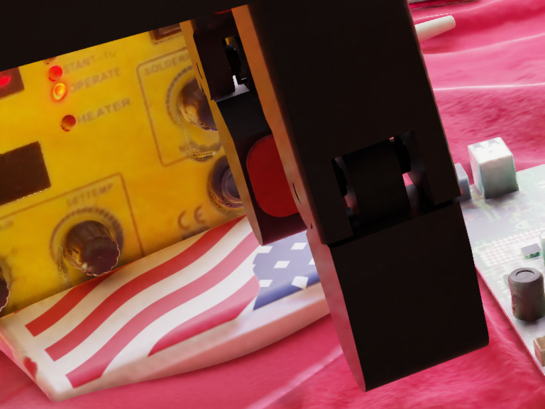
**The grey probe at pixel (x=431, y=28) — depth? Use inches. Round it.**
About 37 inches.

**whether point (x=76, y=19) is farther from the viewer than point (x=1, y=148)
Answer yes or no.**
no

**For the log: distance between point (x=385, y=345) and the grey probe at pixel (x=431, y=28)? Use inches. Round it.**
Somewhere around 15 inches.

